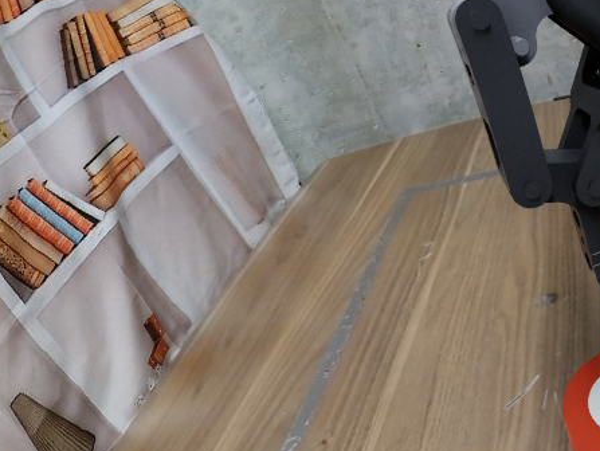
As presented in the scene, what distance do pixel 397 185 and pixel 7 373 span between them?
0.588m

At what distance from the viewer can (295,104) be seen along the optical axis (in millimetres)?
1003

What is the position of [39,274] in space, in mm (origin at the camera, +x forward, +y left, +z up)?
(561, 310, -50)

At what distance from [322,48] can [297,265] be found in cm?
42.4

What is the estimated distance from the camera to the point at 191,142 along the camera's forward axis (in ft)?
2.694

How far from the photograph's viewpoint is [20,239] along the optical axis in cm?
55.2

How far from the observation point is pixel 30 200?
1.889 feet

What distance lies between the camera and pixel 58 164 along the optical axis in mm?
617

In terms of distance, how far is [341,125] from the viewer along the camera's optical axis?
98.9cm

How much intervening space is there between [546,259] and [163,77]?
0.636 meters

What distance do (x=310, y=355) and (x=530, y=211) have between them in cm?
29.3

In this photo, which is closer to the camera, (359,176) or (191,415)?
(191,415)

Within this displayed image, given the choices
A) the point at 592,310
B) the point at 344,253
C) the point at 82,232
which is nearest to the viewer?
the point at 592,310

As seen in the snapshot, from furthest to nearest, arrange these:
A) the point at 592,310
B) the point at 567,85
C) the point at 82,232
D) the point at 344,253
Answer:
the point at 567,85 > the point at 344,253 > the point at 82,232 > the point at 592,310

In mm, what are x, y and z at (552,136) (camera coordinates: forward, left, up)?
(668, -353, 135)

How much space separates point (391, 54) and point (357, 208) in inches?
11.61

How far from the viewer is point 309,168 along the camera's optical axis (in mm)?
1084

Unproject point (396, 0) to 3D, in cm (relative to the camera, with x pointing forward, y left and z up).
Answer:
(79.7, -15.1, 37.6)

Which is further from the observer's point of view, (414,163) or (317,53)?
(317,53)

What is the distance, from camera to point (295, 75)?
3.165 feet

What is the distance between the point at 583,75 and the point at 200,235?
69.2 centimetres

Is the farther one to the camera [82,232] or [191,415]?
[82,232]

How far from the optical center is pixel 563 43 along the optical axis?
0.713 metres
